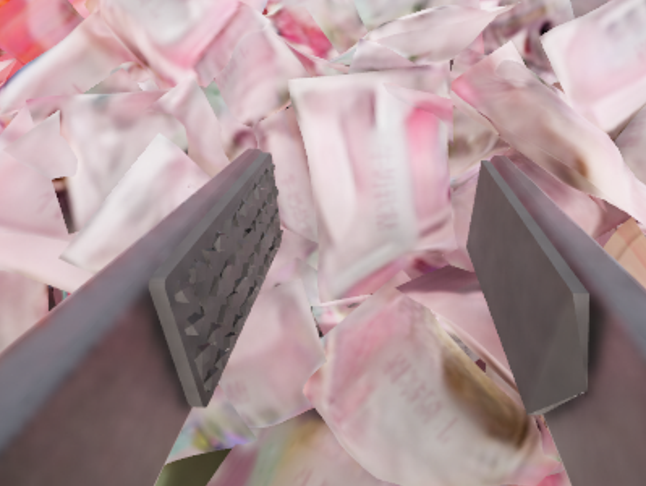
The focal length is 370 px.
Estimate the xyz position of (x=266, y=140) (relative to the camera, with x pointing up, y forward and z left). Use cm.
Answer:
(3.4, 12.2, 1.6)

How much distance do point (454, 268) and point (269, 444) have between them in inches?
2.74

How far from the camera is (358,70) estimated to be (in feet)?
0.34

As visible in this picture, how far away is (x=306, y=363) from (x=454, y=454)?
4.3 centimetres

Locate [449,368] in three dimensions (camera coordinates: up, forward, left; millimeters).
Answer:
(-31, 89, -33)

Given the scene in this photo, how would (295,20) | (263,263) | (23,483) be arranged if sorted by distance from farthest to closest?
(295,20) > (263,263) > (23,483)

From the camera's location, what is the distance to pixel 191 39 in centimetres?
12.4

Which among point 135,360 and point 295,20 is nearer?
point 135,360

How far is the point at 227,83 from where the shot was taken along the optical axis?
0.12m

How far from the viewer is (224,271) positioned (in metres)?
0.06

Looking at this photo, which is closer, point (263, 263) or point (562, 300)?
point (562, 300)

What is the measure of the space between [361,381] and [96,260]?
3.11 inches

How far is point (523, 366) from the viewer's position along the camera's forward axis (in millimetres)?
55

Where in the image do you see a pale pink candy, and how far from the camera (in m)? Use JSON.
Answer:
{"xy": [363, 240], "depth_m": 0.105}

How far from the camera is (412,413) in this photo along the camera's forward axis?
0.282ft

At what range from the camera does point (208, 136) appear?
12.0 centimetres

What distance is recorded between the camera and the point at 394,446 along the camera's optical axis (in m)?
0.09

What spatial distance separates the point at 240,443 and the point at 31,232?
0.09 metres
